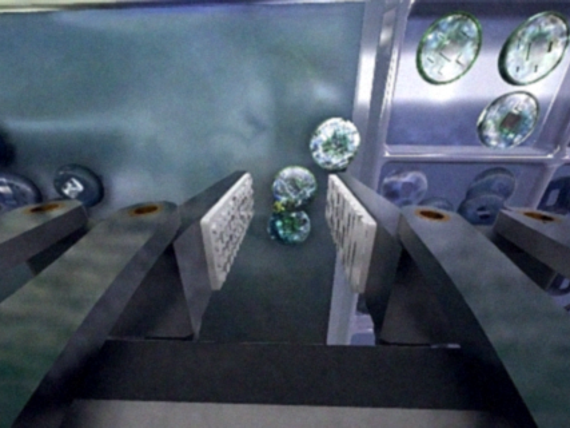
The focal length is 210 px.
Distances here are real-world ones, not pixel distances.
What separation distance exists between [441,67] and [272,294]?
0.176m

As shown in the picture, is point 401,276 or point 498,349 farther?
point 401,276

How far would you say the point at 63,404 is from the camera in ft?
0.052

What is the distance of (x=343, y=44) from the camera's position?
0.107 metres

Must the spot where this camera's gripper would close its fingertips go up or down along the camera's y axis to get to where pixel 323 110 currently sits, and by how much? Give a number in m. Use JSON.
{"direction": "up", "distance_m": 0.050}

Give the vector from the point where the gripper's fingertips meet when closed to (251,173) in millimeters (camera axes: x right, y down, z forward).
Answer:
(-23, -17, 32)

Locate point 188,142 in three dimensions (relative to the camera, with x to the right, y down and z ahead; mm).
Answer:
(-57, -43, 128)

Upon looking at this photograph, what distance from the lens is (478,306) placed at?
0.020m

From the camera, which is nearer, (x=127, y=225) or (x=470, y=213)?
(x=127, y=225)

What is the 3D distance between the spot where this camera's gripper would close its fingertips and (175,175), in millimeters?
81

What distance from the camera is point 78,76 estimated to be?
118 mm

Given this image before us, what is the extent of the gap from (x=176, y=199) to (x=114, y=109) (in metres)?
0.060

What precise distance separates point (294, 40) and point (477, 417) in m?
0.138

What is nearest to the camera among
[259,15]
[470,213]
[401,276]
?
[401,276]

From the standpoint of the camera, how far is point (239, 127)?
0.124 m

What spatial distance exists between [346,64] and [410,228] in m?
0.110

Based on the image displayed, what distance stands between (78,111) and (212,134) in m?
0.077

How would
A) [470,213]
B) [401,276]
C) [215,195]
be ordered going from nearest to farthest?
1. [401,276]
2. [215,195]
3. [470,213]

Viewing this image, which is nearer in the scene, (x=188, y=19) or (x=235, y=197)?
(x=235, y=197)

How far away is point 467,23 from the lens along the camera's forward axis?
0.096 m

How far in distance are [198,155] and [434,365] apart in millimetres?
139

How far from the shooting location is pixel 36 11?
10.7 cm

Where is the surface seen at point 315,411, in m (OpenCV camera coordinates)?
(0.002, 0.015, 0.016)

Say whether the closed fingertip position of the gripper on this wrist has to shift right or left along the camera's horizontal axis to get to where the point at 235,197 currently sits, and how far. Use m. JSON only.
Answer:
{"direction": "left", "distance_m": 0.019}

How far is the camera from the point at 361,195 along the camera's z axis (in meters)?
0.066

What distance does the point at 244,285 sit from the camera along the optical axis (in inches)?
6.66

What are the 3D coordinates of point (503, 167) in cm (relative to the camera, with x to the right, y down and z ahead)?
(13.0, -2.7, 12.4)
